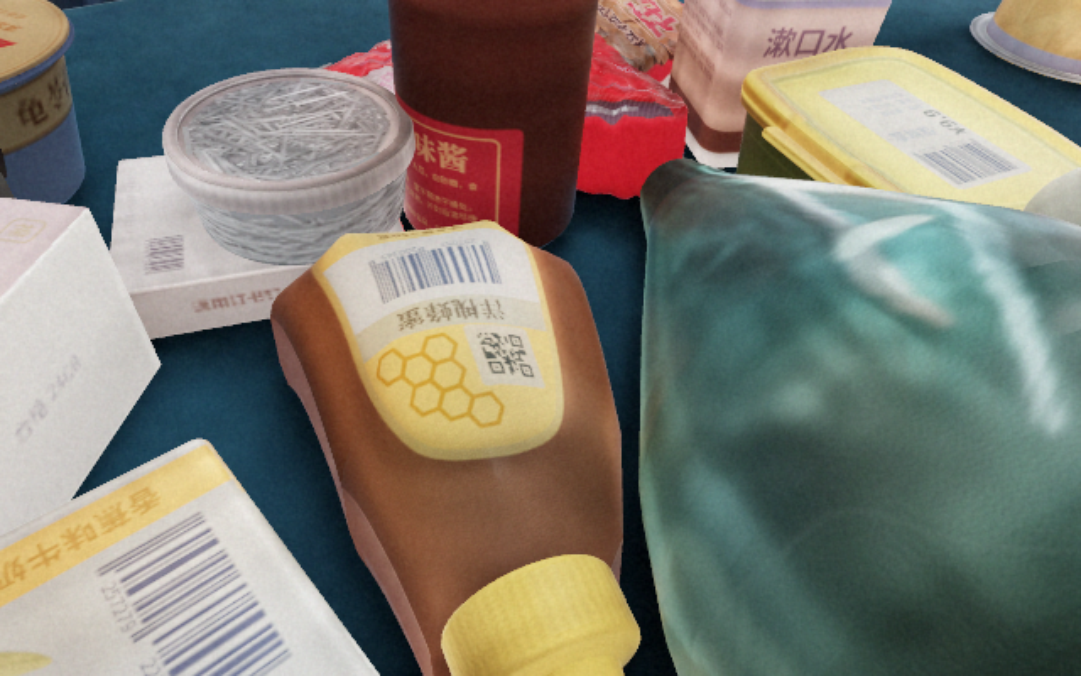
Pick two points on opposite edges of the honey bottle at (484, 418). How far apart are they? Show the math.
Real span ≈ 6.3 cm
Opposite edges: (334, 481), (606, 368)
Span in the image = √((606 − 334)² + (481 − 368)²) = 295 px
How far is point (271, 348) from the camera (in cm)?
19.8
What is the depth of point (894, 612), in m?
0.074
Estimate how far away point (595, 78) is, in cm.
24.5
